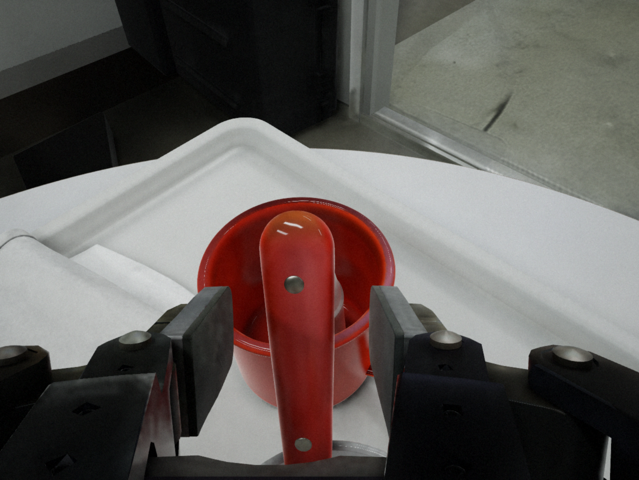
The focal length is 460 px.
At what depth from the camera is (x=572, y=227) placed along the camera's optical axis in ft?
1.117

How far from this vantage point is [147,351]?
0.075 metres

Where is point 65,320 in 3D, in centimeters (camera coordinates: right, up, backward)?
(-14.3, -4.5, -25.8)

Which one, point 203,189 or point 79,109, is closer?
point 203,189

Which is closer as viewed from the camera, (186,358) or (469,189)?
(186,358)

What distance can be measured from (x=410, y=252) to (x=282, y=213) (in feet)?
0.713

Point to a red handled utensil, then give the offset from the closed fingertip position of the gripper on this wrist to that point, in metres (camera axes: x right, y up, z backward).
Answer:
(309, 433), offset (0.002, -0.031, -0.003)

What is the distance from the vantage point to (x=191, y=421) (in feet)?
0.292

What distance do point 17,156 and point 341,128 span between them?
1073 mm

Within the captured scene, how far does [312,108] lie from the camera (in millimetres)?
1616

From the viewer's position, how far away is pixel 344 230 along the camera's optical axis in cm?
24.2

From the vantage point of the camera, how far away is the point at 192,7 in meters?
1.495

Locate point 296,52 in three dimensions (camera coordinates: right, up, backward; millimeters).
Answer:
(-72, 580, -1427)

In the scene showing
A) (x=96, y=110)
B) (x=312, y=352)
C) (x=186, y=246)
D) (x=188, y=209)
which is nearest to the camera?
(x=312, y=352)

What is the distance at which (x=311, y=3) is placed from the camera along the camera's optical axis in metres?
1.358

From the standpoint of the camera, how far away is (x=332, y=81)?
1600mm

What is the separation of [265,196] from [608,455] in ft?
0.883

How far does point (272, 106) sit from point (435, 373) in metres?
1.504
